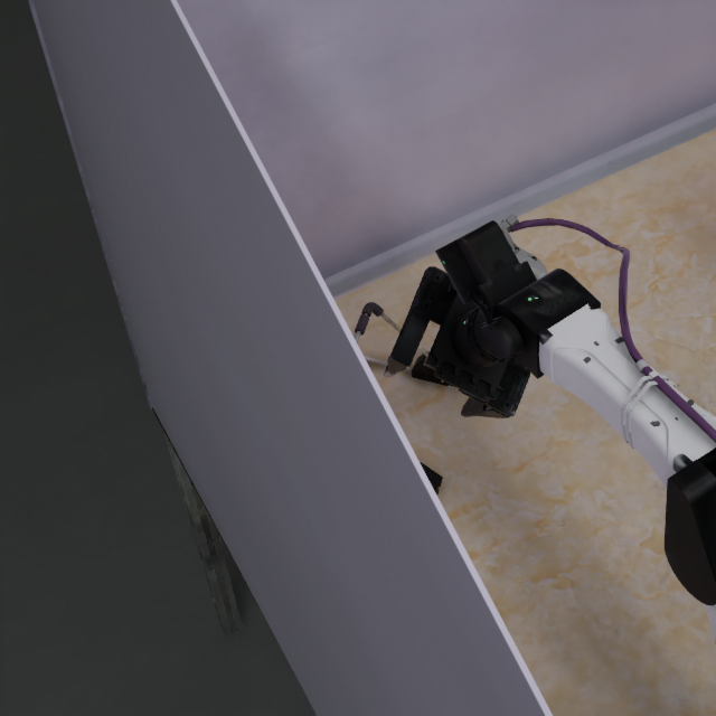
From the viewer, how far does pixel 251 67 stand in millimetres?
1468

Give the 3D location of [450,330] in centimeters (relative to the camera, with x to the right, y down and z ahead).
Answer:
(8.9, -2.6, 141.6)

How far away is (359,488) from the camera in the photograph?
84.2 cm

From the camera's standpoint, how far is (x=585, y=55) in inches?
67.68

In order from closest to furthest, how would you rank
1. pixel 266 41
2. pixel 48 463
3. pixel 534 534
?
pixel 266 41 → pixel 534 534 → pixel 48 463

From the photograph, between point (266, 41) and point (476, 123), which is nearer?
point (266, 41)

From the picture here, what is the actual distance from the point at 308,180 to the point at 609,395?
57.4cm

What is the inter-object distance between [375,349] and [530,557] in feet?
1.053

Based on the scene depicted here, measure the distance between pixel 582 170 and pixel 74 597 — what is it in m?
1.115

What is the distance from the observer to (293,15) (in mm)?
1443

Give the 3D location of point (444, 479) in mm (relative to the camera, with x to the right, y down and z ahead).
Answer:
(96, 135, 1629)

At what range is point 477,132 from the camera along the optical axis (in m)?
1.727

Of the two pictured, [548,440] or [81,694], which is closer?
[548,440]

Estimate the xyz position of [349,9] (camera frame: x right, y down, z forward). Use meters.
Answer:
(-0.008, -0.350, 1.475)

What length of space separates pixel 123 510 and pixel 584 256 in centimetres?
104.3

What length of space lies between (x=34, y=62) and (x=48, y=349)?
75.4 centimetres

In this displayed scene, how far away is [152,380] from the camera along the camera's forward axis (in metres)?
1.685

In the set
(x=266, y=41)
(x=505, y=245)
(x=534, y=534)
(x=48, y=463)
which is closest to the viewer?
(x=505, y=245)

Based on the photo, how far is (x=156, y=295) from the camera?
1.350 meters

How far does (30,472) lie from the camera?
8.345 ft

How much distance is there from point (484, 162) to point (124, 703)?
1069 millimetres

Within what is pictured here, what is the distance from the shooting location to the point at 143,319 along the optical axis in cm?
151.4

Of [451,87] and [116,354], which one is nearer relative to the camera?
[451,87]
